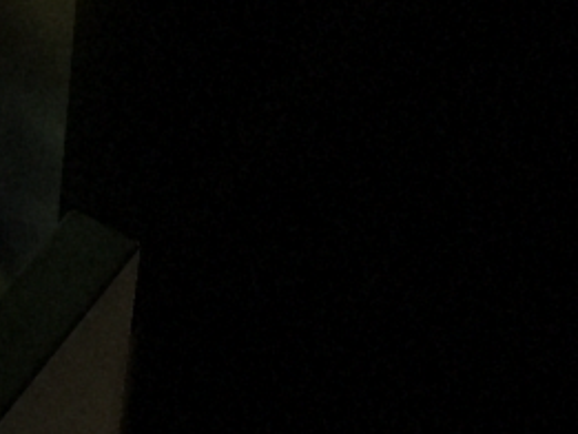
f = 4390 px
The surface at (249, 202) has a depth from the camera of 1.39m.
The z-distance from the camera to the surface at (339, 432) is 1.68m.
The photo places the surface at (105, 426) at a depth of 1.27m.
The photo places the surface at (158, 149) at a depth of 1.30m.
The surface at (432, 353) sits 1.76m from the camera.
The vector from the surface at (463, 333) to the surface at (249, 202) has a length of 0.41m.
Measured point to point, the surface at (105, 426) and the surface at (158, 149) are 0.09m apart.
